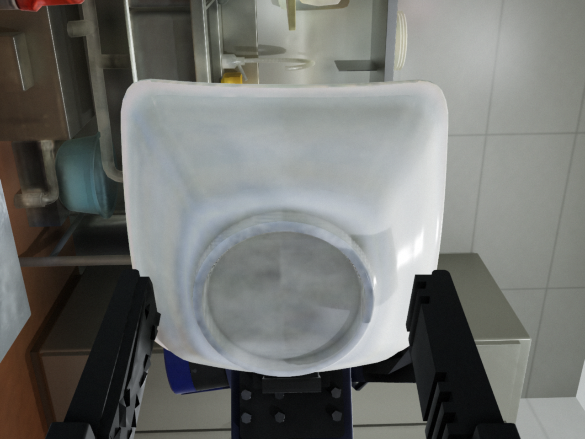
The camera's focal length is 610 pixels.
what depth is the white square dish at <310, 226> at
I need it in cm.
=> Around 12.6 cm.
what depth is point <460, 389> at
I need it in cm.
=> Around 10.5 cm.
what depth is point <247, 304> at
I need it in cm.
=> Around 13.7 cm.
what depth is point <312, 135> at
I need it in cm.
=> Around 13.6 cm.
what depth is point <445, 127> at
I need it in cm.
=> Around 15.3 cm.
